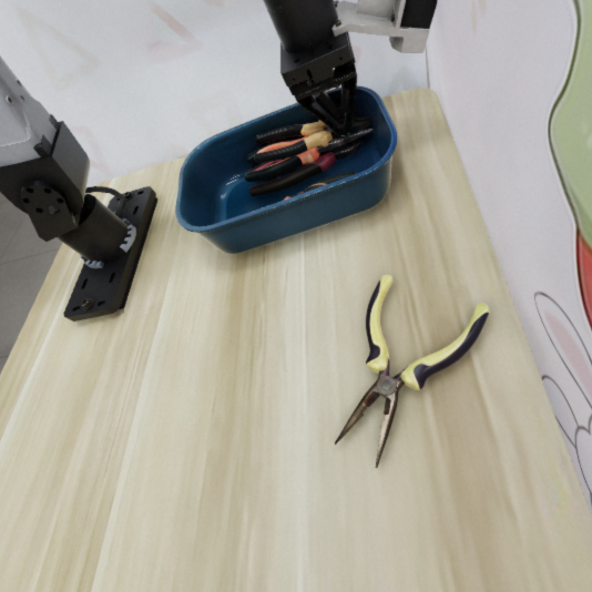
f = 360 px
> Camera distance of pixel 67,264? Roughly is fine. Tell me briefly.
The camera is 53 centimeters from pixel 67,264.
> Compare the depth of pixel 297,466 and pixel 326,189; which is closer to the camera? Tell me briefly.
Going with pixel 297,466.
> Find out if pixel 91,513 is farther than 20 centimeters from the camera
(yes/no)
yes
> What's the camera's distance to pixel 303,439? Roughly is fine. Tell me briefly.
28 centimeters or so.
